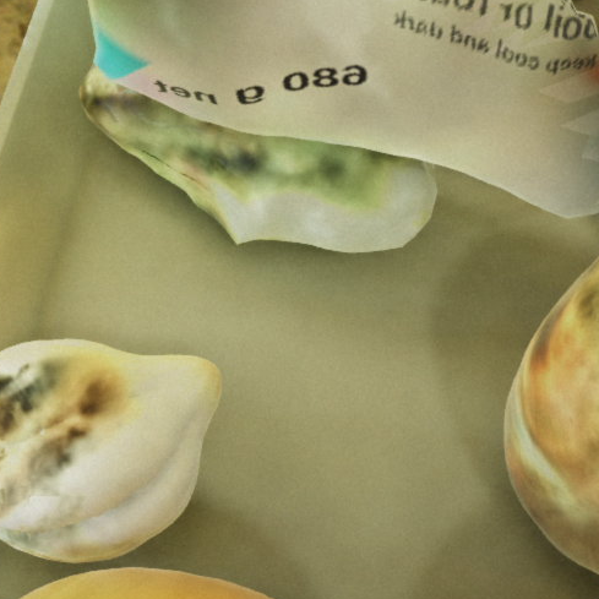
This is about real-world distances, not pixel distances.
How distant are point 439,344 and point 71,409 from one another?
136mm

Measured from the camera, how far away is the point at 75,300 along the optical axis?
9.67 inches

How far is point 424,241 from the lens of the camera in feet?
0.965

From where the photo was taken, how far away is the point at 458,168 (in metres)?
0.238

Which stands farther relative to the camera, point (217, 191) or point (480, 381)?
point (480, 381)

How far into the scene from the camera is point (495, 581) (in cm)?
24.4

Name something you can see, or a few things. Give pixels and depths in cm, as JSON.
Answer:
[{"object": "garlic bulb", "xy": [119, 435], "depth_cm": 16.8}, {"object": "white bag", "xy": [384, 66], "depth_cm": 20.0}]

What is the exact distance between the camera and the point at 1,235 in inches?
8.93

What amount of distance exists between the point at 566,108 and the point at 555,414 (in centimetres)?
7.4

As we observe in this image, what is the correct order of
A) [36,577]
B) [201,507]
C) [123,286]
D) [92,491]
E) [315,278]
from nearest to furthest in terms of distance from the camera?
[92,491], [36,577], [201,507], [123,286], [315,278]

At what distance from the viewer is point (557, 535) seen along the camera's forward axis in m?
0.220

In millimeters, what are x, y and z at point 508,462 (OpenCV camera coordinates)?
(52, 40, 231)

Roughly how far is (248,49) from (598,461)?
0.364ft

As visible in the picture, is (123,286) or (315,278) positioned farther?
(315,278)

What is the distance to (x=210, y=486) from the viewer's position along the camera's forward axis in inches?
9.13

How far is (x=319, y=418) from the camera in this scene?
9.90 inches

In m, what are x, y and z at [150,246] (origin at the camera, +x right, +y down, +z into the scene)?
(-0.042, -0.015, 0.261)

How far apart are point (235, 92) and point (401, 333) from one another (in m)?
0.097
